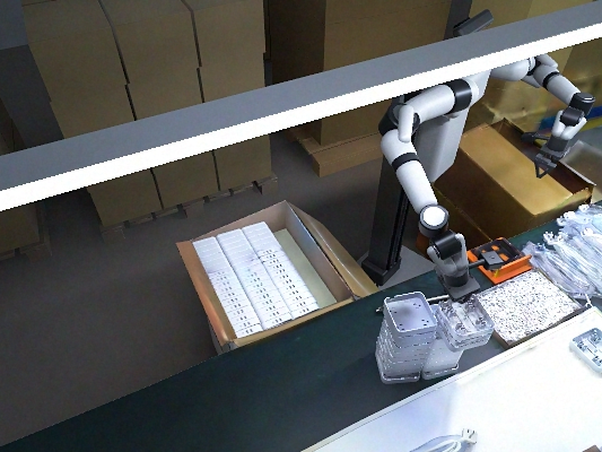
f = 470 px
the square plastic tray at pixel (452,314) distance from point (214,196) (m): 1.93
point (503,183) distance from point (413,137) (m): 0.54
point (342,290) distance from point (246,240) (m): 0.43
